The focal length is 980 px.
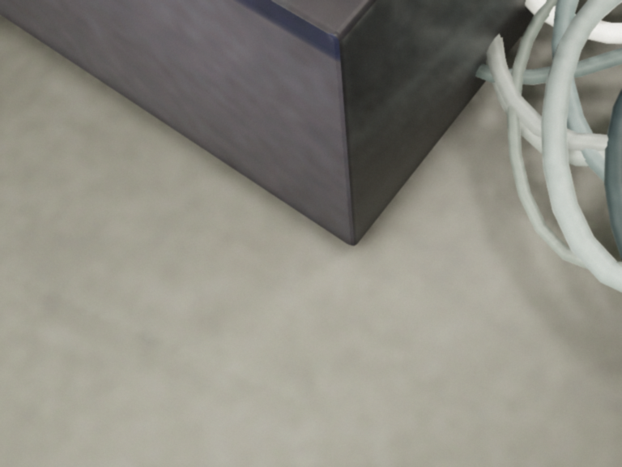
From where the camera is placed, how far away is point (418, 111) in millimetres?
235

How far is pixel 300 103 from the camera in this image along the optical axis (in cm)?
20.5

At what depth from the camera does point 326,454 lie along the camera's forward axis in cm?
23.5

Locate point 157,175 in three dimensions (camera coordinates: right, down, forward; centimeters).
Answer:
(-4.2, -1.6, 27.0)

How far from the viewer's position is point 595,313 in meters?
0.245

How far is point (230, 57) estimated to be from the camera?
0.210 m

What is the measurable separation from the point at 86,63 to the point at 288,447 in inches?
4.82

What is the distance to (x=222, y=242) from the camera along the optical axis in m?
0.260

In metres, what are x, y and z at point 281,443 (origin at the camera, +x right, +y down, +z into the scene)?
(-0.007, 0.051, 0.237)

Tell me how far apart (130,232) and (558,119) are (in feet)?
0.375

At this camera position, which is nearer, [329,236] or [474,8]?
[474,8]

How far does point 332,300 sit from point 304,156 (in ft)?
0.142

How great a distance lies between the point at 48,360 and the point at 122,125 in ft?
0.229

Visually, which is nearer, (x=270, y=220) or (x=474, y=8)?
(x=474, y=8)

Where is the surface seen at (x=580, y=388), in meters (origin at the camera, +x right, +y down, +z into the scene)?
(0.065, 0.037, 0.237)

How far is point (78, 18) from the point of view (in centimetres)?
25.2

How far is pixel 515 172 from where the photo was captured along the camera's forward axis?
247 mm

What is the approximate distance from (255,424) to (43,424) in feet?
0.173

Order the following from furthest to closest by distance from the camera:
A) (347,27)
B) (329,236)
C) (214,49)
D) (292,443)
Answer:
(329,236), (292,443), (214,49), (347,27)

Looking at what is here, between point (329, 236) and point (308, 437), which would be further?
point (329, 236)

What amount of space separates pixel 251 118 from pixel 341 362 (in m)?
0.064

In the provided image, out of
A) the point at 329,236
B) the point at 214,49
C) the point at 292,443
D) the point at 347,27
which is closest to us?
the point at 347,27

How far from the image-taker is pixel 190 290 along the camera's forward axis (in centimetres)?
25.5
